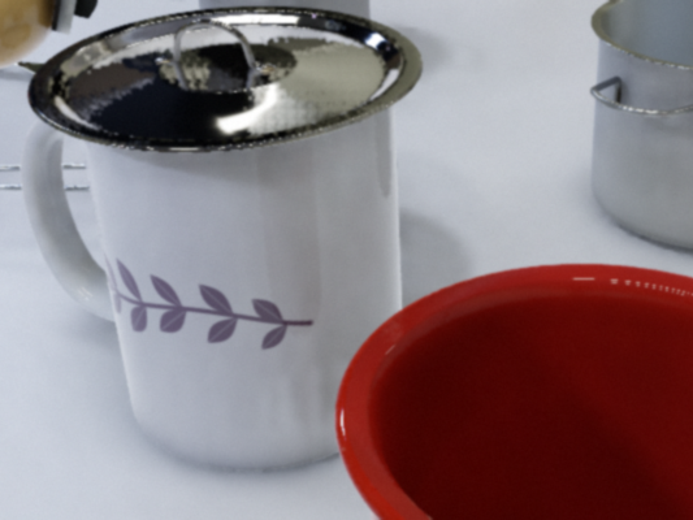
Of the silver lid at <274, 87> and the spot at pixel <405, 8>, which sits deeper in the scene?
Out of the silver lid at <274, 87> and the spot at pixel <405, 8>, the one further from the camera is the spot at pixel <405, 8>.
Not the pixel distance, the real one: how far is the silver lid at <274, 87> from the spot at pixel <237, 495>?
A string stretched from the silver lid at <274, 87> to the spot at pixel <237, 495> would measure 10.7 cm.
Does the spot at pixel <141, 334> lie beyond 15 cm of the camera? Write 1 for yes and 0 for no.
1
